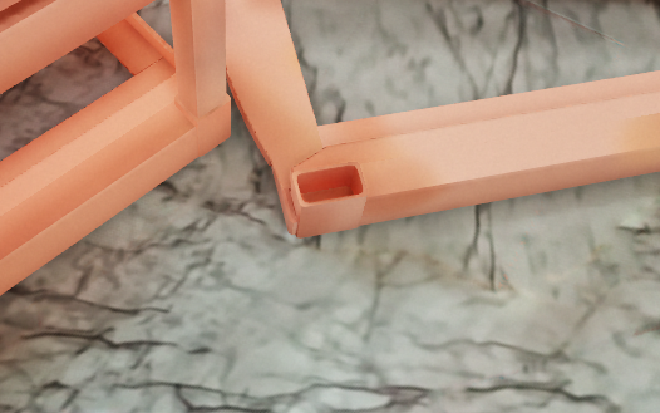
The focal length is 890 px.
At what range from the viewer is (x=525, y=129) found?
1.804ft

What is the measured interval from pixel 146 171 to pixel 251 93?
0.09 metres

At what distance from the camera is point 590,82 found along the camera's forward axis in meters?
0.59

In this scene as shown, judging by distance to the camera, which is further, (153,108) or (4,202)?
(153,108)

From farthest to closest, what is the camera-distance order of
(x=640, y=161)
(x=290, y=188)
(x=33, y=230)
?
(x=640, y=161) > (x=290, y=188) > (x=33, y=230)

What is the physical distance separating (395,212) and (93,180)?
181 mm

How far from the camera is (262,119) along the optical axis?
1.805 feet

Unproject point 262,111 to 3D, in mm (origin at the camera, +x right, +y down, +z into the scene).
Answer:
(-42, -60, 553)

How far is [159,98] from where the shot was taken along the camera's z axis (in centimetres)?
53.6

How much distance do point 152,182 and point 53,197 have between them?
0.07 m

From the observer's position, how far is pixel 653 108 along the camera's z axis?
22.33 inches

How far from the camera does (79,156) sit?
0.51 meters

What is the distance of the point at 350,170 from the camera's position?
0.52 metres

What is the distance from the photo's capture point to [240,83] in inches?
22.13

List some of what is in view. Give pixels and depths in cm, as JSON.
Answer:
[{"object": "orange leg", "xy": [202, 62], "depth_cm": 48.4}]

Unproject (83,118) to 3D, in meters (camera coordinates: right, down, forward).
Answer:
(-0.152, -0.054, 0.539)

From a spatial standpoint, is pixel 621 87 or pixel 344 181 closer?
pixel 344 181

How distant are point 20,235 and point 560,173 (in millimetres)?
321
